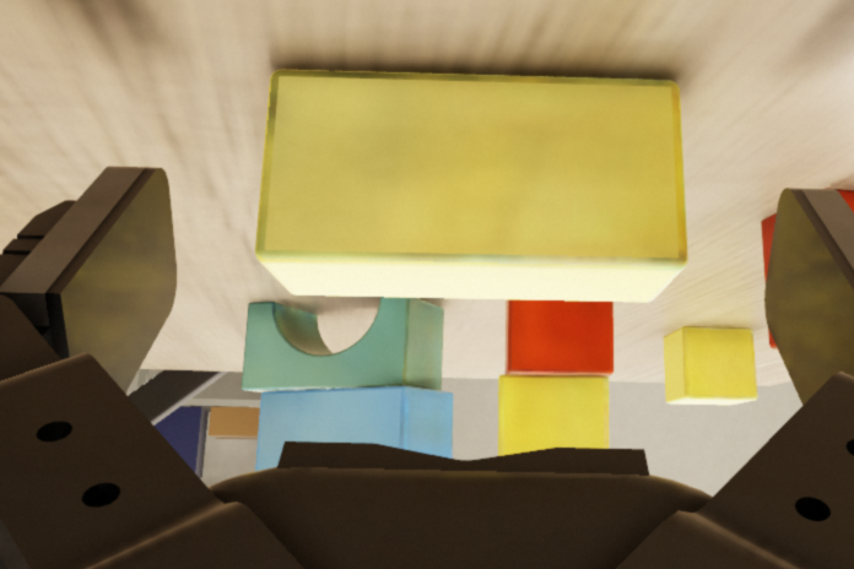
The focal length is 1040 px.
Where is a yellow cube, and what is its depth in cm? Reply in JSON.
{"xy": [692, 350], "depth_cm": 40.3}
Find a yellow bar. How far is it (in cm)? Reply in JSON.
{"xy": [340, 162], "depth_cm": 14.9}
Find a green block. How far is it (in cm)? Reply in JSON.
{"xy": [412, 337], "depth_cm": 34.1}
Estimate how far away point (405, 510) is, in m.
0.081
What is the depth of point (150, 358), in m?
0.536
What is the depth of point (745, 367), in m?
0.405
